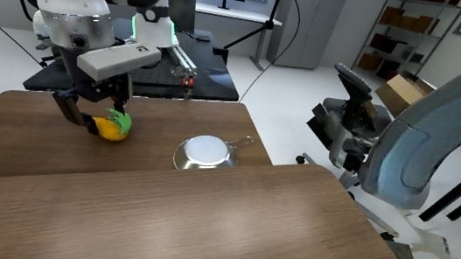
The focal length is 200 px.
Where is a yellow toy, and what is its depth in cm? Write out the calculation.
Position in the image: (112, 130)
Edge pixels: (106, 138), (114, 110)
Size in the image = sqrt((114 - 106)^2 + (138 - 110)^2) = 29 px
Physical size: about 6.1 cm
Distance from the camera = focal length * physical size / size in the image = 200 * 6.1 / 29 = 42.1 cm
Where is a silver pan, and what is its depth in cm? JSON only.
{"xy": [199, 157], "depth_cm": 39.9}
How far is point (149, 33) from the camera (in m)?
0.754
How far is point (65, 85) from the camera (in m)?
0.556
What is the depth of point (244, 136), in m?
0.519
